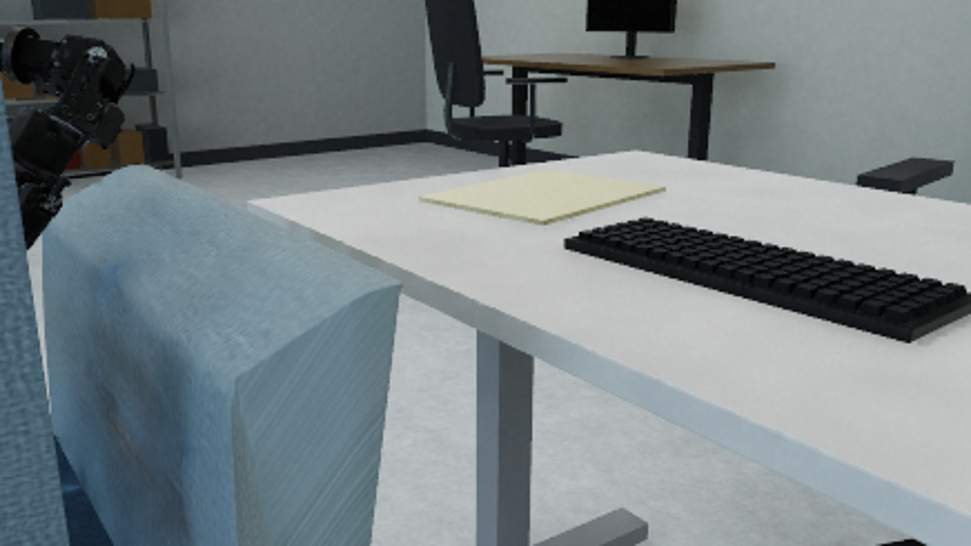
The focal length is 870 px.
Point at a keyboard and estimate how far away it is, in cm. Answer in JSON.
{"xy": [733, 261], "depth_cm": 80.5}
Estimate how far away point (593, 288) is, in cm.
79.6
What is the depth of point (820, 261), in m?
0.80
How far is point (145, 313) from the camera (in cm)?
66.6
